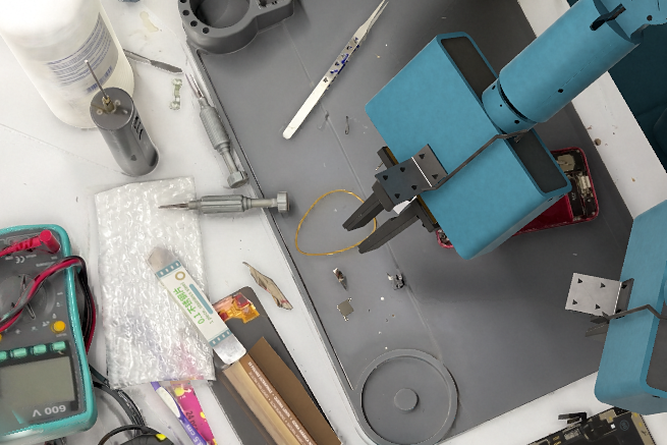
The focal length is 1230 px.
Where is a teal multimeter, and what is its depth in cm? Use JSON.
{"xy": [56, 370], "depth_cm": 98.8}
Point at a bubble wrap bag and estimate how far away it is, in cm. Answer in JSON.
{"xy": [152, 350], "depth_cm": 102.4}
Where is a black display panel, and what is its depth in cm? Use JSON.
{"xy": [236, 406], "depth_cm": 102.9}
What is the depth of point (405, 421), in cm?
101.8
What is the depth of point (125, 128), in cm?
96.8
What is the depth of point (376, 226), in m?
1.054
